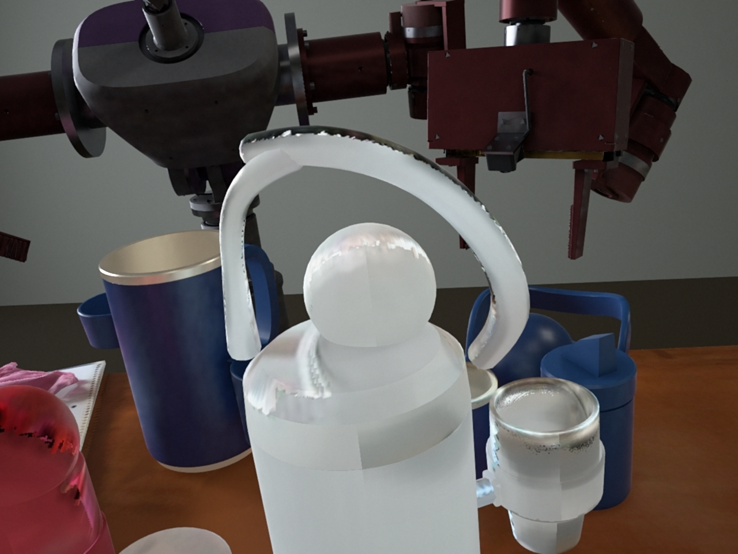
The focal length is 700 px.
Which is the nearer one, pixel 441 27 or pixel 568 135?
pixel 568 135

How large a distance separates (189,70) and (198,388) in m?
0.50

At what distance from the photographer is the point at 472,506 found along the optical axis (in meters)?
0.39

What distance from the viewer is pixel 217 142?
1069mm

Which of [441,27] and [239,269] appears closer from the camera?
[239,269]

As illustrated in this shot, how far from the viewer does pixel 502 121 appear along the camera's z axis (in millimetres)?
572

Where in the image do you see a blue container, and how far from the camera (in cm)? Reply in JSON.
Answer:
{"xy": [606, 303], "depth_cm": 71.1}

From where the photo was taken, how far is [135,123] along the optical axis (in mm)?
1000

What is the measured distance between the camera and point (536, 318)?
2.061 feet

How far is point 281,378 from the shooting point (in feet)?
1.15

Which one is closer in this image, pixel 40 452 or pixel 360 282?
pixel 360 282

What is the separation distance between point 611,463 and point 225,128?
0.73 metres

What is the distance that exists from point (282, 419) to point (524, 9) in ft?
1.27

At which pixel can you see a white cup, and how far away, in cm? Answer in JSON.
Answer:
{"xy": [558, 426], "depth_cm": 46.6}

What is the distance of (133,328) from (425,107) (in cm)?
63.3

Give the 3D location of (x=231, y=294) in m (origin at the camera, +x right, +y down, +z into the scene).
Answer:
(-0.075, 0.010, 0.383)

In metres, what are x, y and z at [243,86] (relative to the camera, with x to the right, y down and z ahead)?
(-0.173, -0.262, 0.966)

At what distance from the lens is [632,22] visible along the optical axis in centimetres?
70.2

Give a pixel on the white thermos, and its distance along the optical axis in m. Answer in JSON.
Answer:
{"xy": [303, 505], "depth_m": 0.348}

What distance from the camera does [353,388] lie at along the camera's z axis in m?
0.34
